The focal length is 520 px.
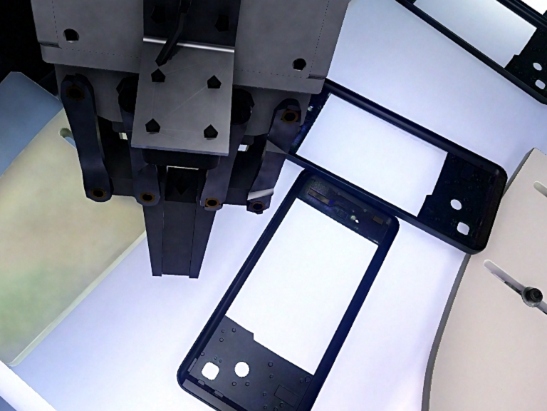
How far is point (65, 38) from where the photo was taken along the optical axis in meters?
0.155

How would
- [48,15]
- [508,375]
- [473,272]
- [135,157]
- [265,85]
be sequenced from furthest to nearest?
[473,272] > [508,375] > [135,157] > [265,85] > [48,15]

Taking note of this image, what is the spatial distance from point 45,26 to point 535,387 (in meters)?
0.341

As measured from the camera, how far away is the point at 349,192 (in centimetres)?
37.1

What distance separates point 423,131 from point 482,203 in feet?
0.228

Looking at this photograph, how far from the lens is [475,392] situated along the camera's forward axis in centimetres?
32.5

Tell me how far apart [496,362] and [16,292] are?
29.9 centimetres

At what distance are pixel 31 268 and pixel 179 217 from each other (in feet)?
0.427

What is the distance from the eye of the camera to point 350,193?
371 millimetres

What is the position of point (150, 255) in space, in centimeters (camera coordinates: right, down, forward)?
(-5.9, 2.4, 24.9)

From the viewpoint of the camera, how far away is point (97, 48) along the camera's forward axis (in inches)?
6.20

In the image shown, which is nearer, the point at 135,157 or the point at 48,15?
the point at 48,15

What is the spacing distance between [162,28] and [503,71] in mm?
372

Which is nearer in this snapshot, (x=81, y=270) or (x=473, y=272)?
(x=81, y=270)

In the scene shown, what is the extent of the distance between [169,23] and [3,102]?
0.399 metres

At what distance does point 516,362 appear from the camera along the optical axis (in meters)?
0.337

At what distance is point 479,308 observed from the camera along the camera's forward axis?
34.8 centimetres

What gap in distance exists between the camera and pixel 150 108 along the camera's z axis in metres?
0.147

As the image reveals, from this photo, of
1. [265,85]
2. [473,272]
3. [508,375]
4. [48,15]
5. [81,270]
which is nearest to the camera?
[48,15]

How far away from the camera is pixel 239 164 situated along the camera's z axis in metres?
0.228

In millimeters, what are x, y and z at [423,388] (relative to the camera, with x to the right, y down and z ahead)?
(95, 116, 330)

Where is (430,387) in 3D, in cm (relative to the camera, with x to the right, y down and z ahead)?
(9.7, 11.3, 32.2)
